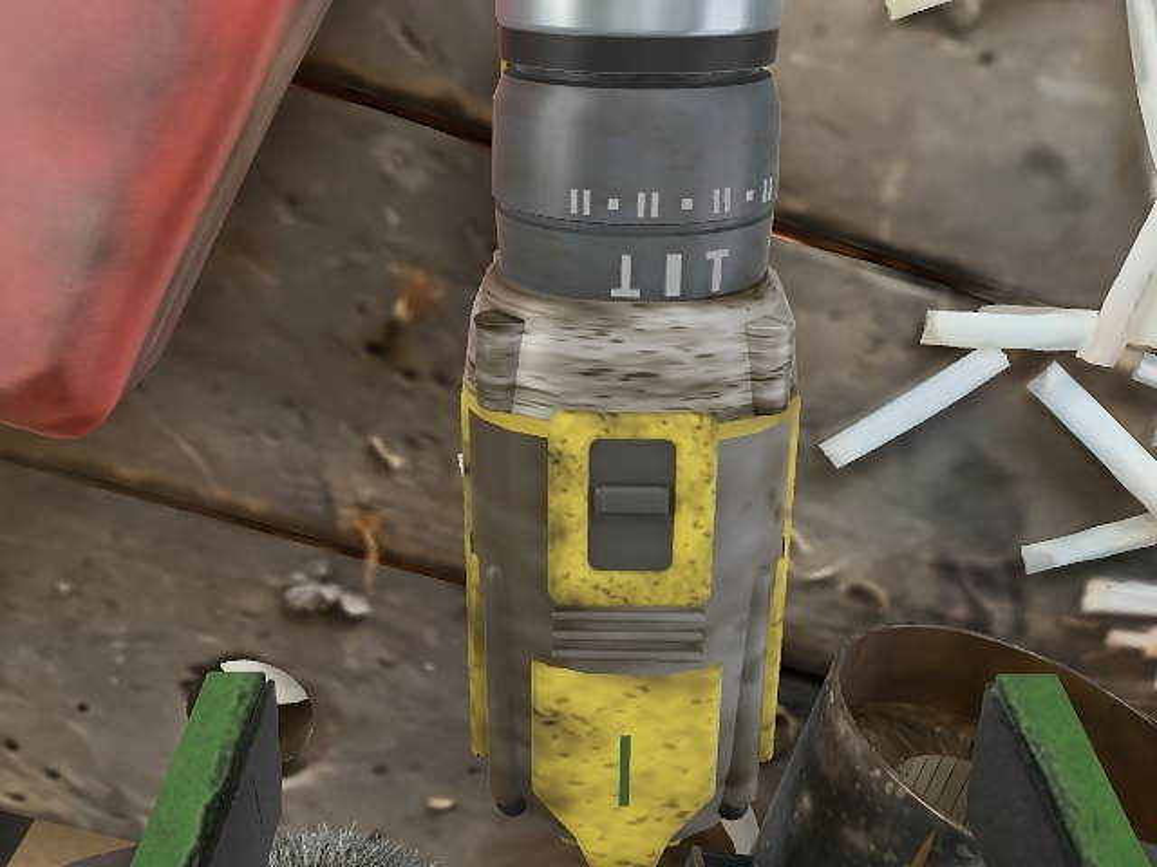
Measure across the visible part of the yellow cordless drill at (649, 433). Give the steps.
Physical size ≈ 5.2 cm
Edge pixels: (462, 433), (797, 433)
Size in the image = 797 - 462 = 335 px
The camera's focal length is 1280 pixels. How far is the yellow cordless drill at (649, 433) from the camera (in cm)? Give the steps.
Depth = focal length · physical size / size in the image = 1280 · 5.2 / 335 = 19.9 cm
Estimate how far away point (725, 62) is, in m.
0.17
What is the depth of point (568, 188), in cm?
17.9
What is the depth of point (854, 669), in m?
0.45
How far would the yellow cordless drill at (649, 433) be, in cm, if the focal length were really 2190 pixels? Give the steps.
Depth = focal length · physical size / size in the image = 2190 · 5.2 / 335 = 34.0 cm
